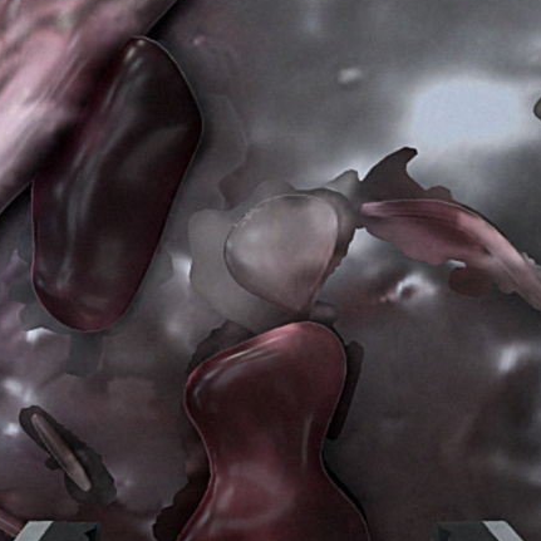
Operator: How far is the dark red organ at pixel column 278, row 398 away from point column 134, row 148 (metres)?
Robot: It's about 0.071 metres.
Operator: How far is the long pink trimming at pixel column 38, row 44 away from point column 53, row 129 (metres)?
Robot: It's about 0.019 metres.
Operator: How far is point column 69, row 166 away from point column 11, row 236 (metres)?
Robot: It's about 0.027 metres.
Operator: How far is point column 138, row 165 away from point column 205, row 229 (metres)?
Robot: It's about 0.024 metres.
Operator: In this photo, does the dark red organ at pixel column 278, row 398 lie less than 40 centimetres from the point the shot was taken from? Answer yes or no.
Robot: yes
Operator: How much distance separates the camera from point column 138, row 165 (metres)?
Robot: 0.159 metres from the camera.
